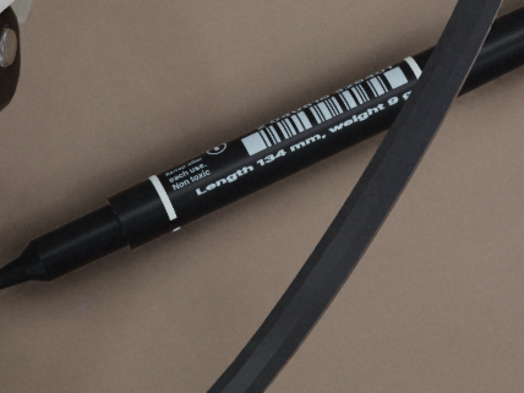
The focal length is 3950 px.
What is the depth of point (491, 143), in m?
0.719
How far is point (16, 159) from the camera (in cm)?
71.1
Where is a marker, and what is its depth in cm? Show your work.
Location: (96, 229)
Opposite edges: (190, 158), (215, 211)
Apparent size = sqrt((215 - 190)**2 + (211 - 158)**2) = 59 px
Real size ~ 1.1 cm
Distance from the camera = focal length * real size / apparent size = 3950 * 1.1 / 59 = 73.6 cm
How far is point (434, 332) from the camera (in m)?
0.711
